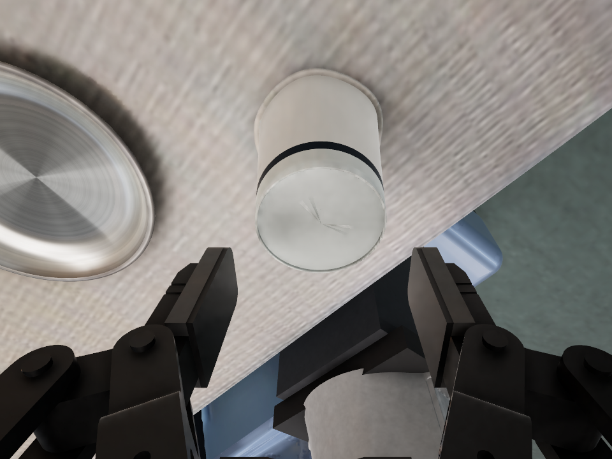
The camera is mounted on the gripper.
**Question:** How much farther into the scene does point (573, 48) lie than point (446, 324)?
(1) 4.4 cm
(2) 9.2 cm
**Answer:** 2

**Question:** Looking at this photo, is point (392, 119) or the white cup at (305, 112) farther from where the picture was taken?
(1) the white cup at (305, 112)
(2) point (392, 119)
**Answer:** 2

**Question:** Not the pixel distance, the real one: how far is the white cup at (305, 112) from point (30, 143)?
(1) 10.1 cm
(2) 24.7 cm
(3) 38.6 cm
(4) 15.8 cm
**Answer:** 4

**Question:** Of point (30, 143) and point (313, 58), which one is farther from the camera?
(1) point (30, 143)
(2) point (313, 58)
**Answer:** 1

**Question:** How far off is point (160, 58) from whoever took this picture?
(1) 8.8 cm
(2) 4.1 cm
(3) 18.8 cm
(4) 1.9 cm
**Answer:** 3

**Question:** Camera-to-point (276, 27) range?
(1) 17.7 cm
(2) 12.6 cm
(3) 9.0 cm
(4) 24.9 cm
**Answer:** 1

